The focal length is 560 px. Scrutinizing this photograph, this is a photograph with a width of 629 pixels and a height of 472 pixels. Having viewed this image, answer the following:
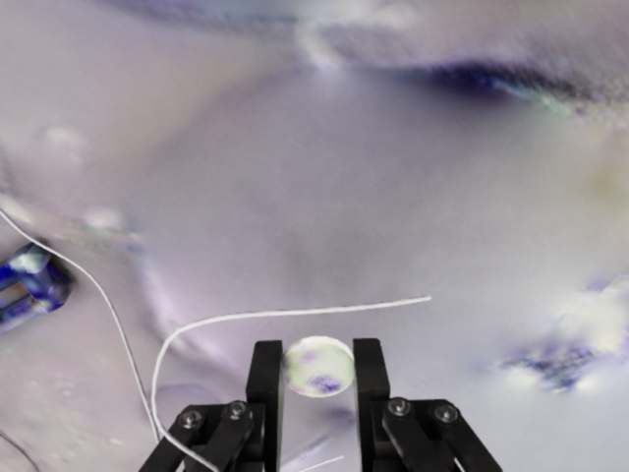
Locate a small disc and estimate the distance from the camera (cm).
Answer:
(316, 372), 15.1 cm

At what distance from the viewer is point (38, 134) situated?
0.15m

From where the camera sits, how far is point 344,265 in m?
0.17

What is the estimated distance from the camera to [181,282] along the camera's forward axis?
0.18 meters

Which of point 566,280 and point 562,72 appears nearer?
point 562,72

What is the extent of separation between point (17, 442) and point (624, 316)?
0.746 ft

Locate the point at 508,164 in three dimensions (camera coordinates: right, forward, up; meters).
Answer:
(0.054, 0.155, 0.020)

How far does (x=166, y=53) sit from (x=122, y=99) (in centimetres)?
1.8

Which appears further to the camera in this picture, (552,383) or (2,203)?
(552,383)

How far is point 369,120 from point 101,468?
0.18 meters

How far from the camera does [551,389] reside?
20.0 centimetres

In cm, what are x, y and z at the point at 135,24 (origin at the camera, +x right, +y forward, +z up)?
(-4.4, 13.7, 5.2)

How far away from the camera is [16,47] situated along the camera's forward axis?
0.14m

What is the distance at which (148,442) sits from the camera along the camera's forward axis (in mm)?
217

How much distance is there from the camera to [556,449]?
0.710 ft

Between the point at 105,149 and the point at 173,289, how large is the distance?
0.05 metres

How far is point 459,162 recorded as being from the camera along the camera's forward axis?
0.15m

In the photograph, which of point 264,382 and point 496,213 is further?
point 496,213
